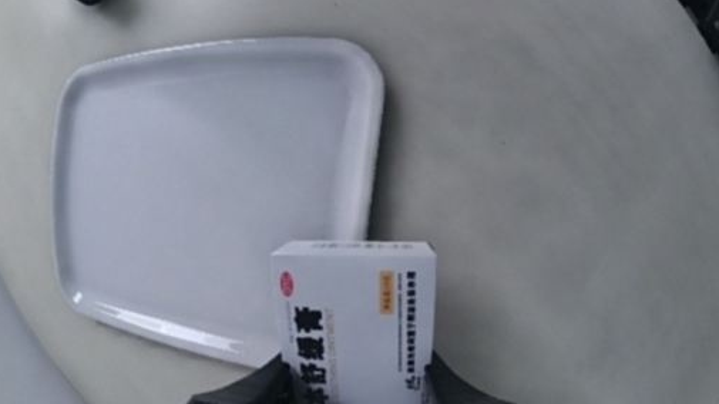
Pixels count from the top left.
Determine whether the white tray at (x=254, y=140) is within 5.7 cm of the end-effector fingertips. Answer in JSON.
Answer: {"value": false}
